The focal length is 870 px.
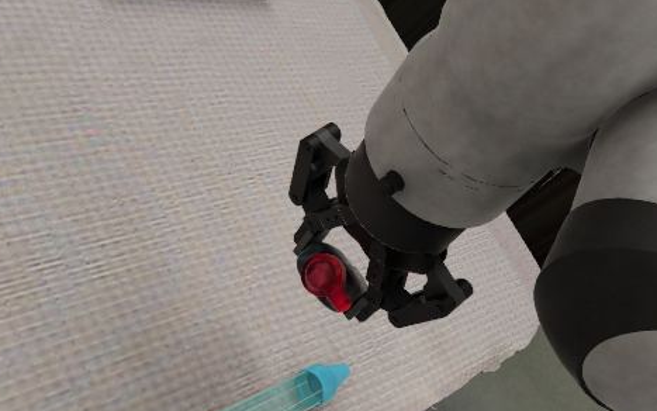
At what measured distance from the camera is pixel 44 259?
0.627 meters

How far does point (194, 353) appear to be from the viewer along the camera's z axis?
2.197 ft

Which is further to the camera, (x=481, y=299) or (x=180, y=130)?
(x=481, y=299)

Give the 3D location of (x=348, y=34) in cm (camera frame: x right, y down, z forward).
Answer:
(2.4, -20.8, 106.0)

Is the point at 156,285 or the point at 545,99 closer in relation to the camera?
the point at 545,99

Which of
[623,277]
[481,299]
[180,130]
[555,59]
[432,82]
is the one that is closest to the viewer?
[623,277]

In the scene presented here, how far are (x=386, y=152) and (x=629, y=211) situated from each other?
13.9 cm

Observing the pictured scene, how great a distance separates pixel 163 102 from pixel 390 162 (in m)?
0.418

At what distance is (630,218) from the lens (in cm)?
30.6

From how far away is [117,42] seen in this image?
0.791 meters

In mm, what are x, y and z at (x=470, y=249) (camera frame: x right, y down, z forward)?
(161, 50, 989)

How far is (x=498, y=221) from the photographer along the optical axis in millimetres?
1061

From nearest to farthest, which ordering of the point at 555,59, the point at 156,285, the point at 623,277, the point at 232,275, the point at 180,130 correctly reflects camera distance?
the point at 623,277
the point at 555,59
the point at 156,285
the point at 232,275
the point at 180,130

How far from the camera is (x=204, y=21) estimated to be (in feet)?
2.918

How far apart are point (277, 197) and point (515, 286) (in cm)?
33.9

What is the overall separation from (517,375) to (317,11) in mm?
1387

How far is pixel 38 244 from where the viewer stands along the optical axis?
2.069 ft

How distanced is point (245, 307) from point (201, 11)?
335 millimetres

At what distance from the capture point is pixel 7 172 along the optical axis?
2.116 feet

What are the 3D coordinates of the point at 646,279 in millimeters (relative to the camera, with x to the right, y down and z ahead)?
(106, 25, 292)

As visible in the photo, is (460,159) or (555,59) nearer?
(555,59)

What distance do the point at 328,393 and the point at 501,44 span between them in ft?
1.375

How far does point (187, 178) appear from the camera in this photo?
0.760 metres
